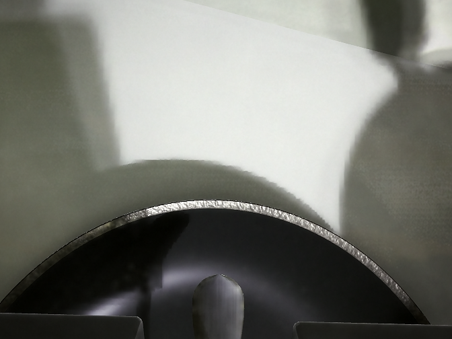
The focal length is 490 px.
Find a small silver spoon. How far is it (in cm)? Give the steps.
Pixel: (216, 295)
Edge pixels: (192, 306), (243, 306)
Size in the image = 243 - 192 = 51 px
True size ≈ 1.7 cm
Distance = focal length × true size / size in the image = 490 × 1.7 / 51 = 16.3 cm
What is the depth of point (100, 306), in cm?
21.1
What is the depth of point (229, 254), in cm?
21.9
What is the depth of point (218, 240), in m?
0.216
